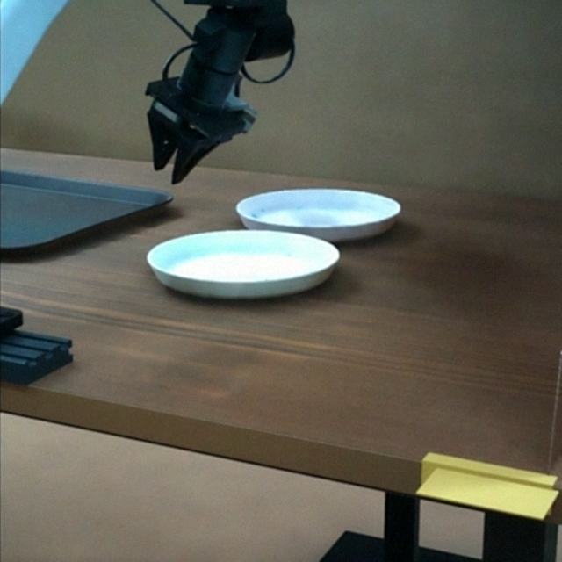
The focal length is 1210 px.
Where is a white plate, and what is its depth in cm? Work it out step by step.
Position in the image: (255, 277)
Opposite edges: (151, 265), (334, 265)
Apparent span = 334 - 151 = 183 px
Actual span ≈ 18.4 cm
Depth = focal length · actual span / apparent span = 1210 · 18.4 / 183 = 121.7 cm
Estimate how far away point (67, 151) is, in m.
1.832
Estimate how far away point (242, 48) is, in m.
1.297
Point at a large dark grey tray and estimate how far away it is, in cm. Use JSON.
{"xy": [72, 208], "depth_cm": 147.6}
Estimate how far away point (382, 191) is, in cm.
157.1
